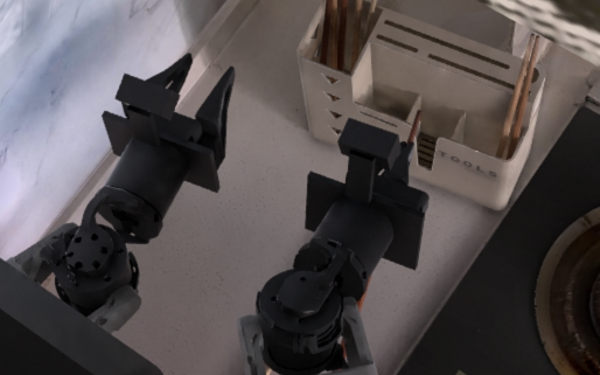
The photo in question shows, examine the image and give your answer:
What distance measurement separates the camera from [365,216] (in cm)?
105.4

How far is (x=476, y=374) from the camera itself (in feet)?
4.184

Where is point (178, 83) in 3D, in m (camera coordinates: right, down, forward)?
(-0.109, -0.092, 1.167)

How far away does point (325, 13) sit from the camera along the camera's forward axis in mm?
1257

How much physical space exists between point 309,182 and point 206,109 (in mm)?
110

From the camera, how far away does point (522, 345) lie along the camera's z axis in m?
1.280

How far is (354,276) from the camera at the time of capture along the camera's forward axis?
1.029m

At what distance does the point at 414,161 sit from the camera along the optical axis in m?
1.320

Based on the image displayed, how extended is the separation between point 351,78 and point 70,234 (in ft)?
1.026

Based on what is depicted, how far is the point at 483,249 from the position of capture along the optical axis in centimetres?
131.8

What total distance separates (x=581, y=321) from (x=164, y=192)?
45.0 centimetres

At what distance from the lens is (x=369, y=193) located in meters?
1.035

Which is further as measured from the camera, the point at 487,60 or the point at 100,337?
the point at 487,60

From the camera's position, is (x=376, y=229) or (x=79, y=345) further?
(x=376, y=229)

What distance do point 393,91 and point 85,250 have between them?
1.306 feet

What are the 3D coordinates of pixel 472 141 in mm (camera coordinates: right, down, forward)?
(173, -46, 1321)

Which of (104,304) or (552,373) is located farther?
(552,373)
